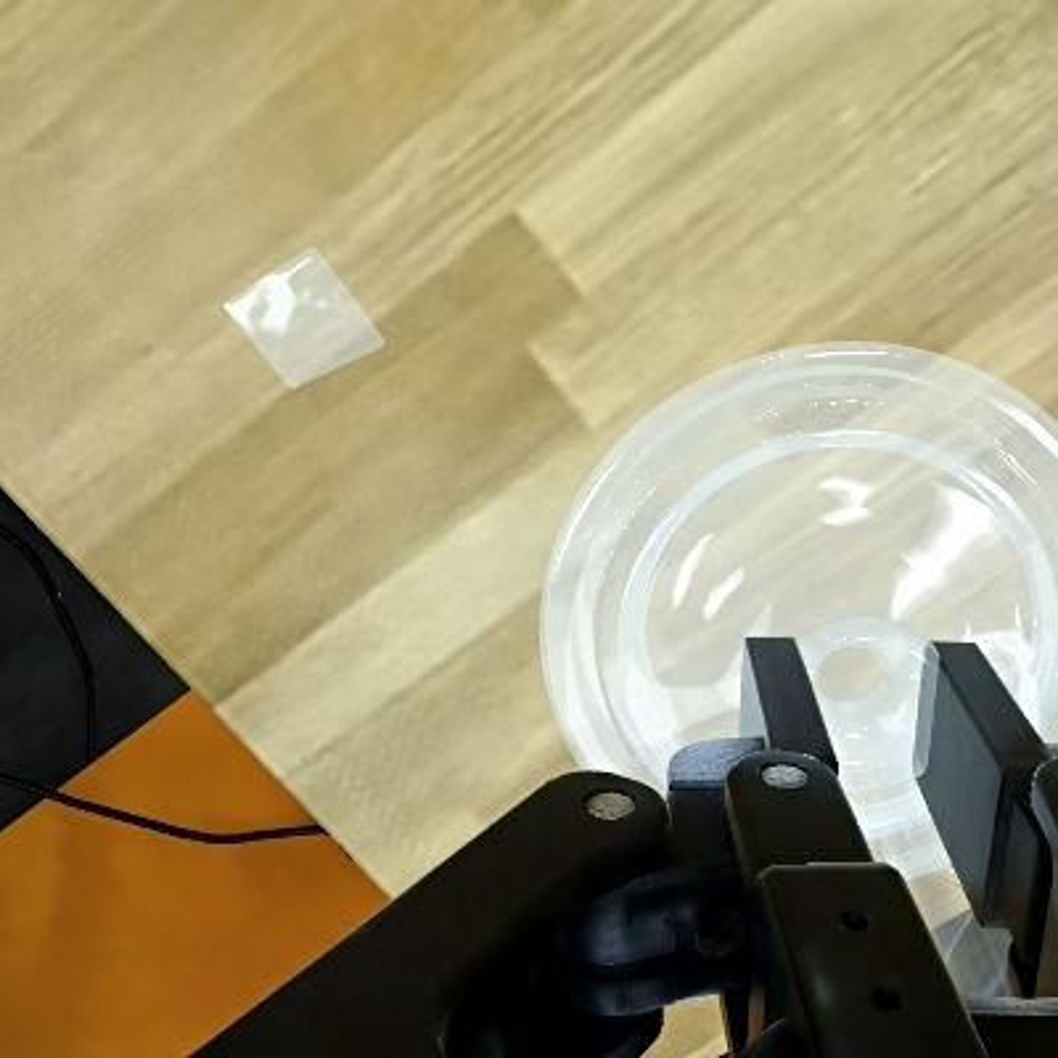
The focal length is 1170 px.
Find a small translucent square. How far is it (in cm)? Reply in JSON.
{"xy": [294, 321], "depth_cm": 28.7}
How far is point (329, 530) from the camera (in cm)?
30.6
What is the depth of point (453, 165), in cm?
27.8
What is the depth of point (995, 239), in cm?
28.4
